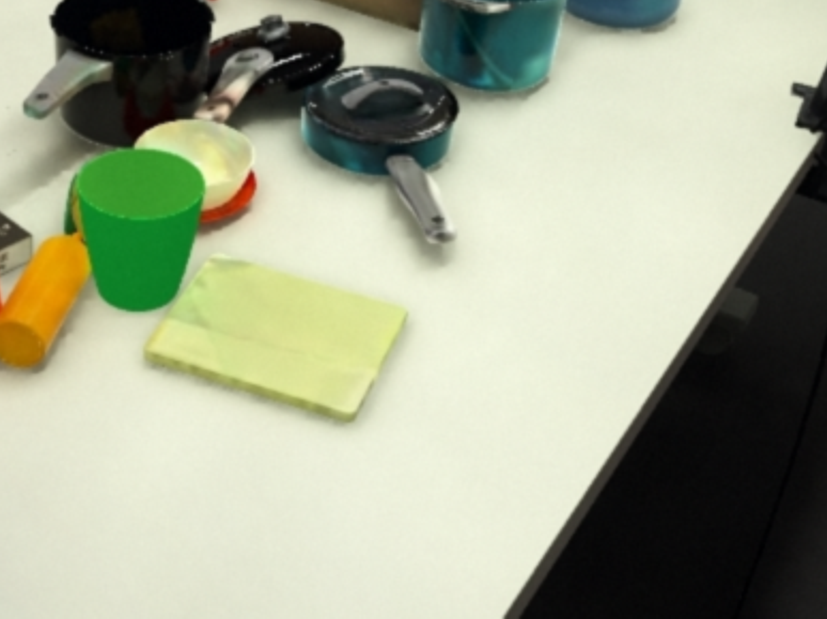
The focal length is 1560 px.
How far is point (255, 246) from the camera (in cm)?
103.1
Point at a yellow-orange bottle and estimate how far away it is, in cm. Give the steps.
Position in the image: (39, 304)
Edges: (17, 283), (68, 313)
Size in the image = sqrt((68 - 17)^2 + (313 - 283)^2) = 59 px
Physical size: about 3.5 cm
Distance = focal length * physical size / size in the image = 1560 * 3.5 / 59 = 92.5 cm
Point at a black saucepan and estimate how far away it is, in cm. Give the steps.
Position in the image: (112, 58)
Edges: (53, 38), (207, 84)
Size in the image = sqrt((207 - 53)^2 + (84 - 38)^2) = 161 px
Physical size: about 11.4 cm
Distance = focal length * physical size / size in the image = 1560 * 11.4 / 161 = 110.5 cm
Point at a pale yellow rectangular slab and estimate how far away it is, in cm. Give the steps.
Position in the image: (240, 348)
Edges: (175, 303), (382, 366)
Size in the image = sqrt((382 - 175)^2 + (366 - 303)^2) = 216 px
Physical size: about 13.4 cm
Distance = focal length * physical size / size in the image = 1560 * 13.4 / 216 = 96.8 cm
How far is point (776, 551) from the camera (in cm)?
188.8
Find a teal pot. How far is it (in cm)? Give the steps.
Position in the image: (509, 7)
Edges: (423, 5), (561, 22)
Size in the image = sqrt((561 - 423)^2 + (22 - 5)^2) = 139 px
Physical size: about 11.0 cm
Distance = focal length * physical size / size in the image = 1560 * 11.0 / 139 = 123.5 cm
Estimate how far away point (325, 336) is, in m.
0.94
